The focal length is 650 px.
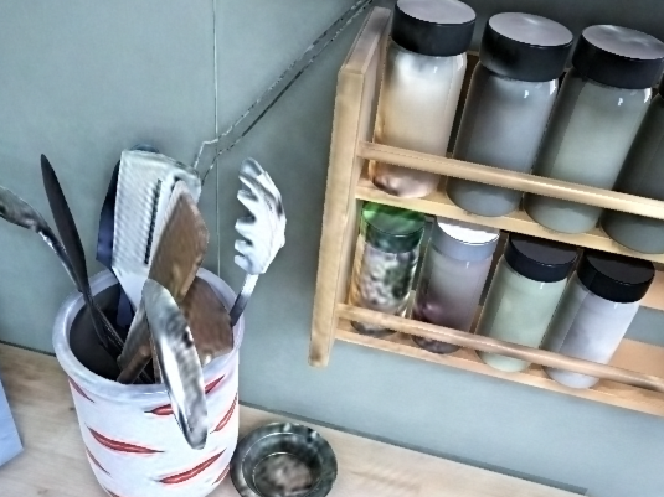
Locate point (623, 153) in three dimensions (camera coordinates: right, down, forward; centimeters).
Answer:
(15.6, -5.1, 35.0)

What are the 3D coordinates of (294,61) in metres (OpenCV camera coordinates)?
(-0.024, -0.122, 0.422)

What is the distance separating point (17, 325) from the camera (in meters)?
0.675

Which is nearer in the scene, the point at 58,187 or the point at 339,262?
the point at 339,262

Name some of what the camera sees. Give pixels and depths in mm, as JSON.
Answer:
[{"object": "small dish", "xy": [272, 474], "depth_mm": 606}, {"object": "metal serving spoon", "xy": [165, 338], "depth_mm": 342}, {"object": "white pasta server", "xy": [262, 252], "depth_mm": 418}, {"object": "wooden spatula", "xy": [175, 267], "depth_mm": 424}, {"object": "spice rack jar", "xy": [597, 87], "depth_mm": 328}]

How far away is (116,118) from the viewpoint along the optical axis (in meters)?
0.490

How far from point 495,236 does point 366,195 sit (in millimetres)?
87

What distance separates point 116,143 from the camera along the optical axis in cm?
50.4

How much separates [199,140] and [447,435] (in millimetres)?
364

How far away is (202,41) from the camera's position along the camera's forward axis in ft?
1.424

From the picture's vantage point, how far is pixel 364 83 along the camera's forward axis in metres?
0.325

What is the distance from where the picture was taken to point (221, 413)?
0.527m

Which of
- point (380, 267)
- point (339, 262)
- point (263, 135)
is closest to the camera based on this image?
point (339, 262)

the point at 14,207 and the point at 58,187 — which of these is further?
the point at 14,207

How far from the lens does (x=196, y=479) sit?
0.551 meters

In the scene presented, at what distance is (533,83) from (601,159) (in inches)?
2.22

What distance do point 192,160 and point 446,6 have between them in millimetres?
236

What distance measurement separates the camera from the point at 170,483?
539 mm
